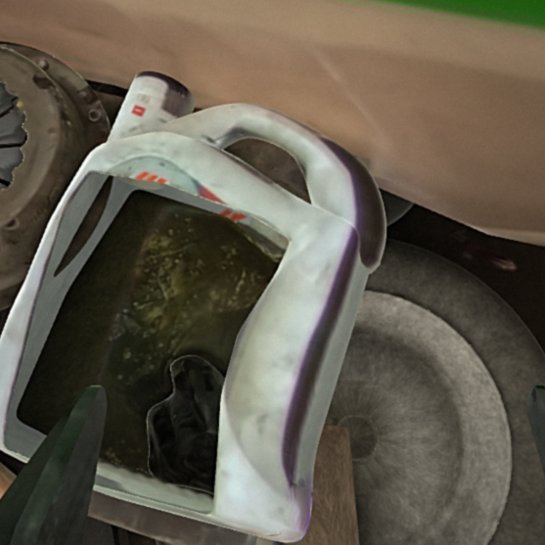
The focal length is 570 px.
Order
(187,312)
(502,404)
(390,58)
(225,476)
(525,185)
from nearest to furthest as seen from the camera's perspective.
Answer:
(225,476) < (390,58) < (187,312) < (525,185) < (502,404)

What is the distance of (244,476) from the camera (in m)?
0.310

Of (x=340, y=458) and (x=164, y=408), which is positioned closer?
(x=164, y=408)

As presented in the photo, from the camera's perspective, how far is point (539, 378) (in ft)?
2.384

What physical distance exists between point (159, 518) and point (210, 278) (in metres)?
0.163

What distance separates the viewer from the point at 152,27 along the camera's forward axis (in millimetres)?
417

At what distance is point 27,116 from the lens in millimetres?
391

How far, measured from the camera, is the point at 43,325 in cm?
40.6

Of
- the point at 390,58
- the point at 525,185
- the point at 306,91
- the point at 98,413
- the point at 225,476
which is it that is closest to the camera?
the point at 98,413

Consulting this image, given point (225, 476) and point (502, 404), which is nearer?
point (225, 476)

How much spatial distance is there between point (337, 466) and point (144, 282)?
1.231 feet

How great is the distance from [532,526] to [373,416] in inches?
8.63

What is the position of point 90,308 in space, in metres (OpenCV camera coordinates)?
(-0.130, 0.026, 0.411)

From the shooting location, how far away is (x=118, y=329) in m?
0.406

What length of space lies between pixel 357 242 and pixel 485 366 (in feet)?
1.549

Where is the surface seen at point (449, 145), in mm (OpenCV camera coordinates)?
(141, -102, 453)

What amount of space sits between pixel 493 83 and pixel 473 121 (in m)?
0.046

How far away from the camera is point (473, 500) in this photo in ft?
2.375

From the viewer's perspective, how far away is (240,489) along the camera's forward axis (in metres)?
0.309

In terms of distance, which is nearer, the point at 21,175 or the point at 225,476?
the point at 225,476

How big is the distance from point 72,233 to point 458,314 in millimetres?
532

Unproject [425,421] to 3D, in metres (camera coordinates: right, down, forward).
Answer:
(0.197, 0.191, 0.740)

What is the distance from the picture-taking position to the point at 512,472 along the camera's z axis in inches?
27.86
